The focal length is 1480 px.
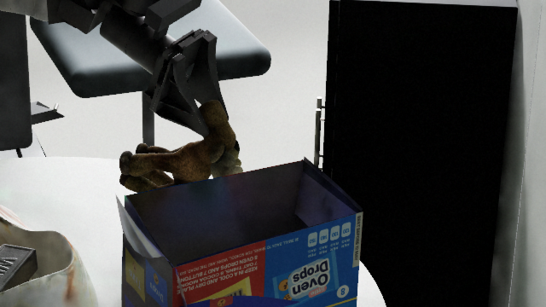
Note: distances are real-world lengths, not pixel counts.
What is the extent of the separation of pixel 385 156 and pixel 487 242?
0.258 metres

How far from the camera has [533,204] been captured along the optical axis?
2.237 m

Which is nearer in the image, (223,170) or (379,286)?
(223,170)

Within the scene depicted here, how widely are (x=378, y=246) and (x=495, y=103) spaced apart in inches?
13.94

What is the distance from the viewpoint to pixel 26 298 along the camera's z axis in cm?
175.1

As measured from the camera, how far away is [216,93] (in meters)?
2.007

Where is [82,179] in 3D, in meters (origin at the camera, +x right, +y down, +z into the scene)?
(-0.282, 0.039, 2.189)

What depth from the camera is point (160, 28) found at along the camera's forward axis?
1.924m

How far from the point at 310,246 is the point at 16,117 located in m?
0.961

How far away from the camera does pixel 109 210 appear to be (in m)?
2.106

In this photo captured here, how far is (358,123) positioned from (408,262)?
0.981ft

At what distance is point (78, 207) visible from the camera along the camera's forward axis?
2111mm

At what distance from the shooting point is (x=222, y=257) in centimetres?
154.9

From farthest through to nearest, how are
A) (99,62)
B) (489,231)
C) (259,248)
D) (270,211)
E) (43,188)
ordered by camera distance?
(99,62)
(489,231)
(43,188)
(270,211)
(259,248)

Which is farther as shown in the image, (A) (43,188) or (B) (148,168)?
(A) (43,188)

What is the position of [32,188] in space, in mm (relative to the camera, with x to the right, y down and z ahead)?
(-351, 52, 2159)

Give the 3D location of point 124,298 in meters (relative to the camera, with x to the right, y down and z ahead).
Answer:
(-0.172, 0.167, 1.706)

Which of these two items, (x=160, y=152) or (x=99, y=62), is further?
(x=99, y=62)

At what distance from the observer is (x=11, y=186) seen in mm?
2165

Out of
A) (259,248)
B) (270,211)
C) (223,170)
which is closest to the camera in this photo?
(259,248)

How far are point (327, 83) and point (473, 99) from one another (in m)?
0.258

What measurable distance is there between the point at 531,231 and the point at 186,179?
1.863 ft

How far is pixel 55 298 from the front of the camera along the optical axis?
178.4 cm
